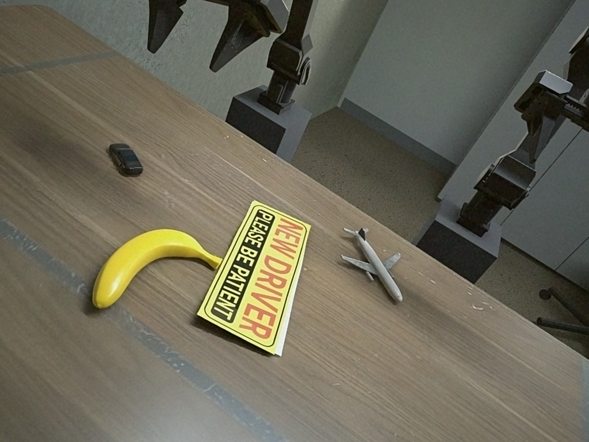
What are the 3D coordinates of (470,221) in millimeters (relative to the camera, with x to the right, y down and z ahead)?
(356, 1, 949)

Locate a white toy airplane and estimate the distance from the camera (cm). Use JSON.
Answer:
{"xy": [371, 257], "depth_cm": 73.0}

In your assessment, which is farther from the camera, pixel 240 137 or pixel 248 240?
pixel 240 137

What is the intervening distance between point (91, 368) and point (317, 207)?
45.9cm

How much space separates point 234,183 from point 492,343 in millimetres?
473

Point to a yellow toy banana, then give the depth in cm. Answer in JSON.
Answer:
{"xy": [112, 278], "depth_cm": 49.9}

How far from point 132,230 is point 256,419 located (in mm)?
288

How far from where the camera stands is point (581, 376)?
729 mm

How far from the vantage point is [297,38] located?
3.016 feet

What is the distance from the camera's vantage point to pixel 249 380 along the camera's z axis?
0.51 metres

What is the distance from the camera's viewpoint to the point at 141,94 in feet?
2.87

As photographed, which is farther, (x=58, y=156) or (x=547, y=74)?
(x=58, y=156)

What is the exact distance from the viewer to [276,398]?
0.50 metres

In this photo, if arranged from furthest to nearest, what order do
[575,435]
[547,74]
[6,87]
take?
[6,87] > [575,435] > [547,74]

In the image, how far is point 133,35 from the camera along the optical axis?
130.4 centimetres

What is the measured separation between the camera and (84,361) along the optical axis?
1.488 ft

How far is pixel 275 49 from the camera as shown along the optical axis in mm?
945

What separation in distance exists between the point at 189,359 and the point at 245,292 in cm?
12.3

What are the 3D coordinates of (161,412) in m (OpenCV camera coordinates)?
(-0.126, 0.182, 0.444)

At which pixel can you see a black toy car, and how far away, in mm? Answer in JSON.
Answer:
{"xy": [126, 160], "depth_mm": 680}
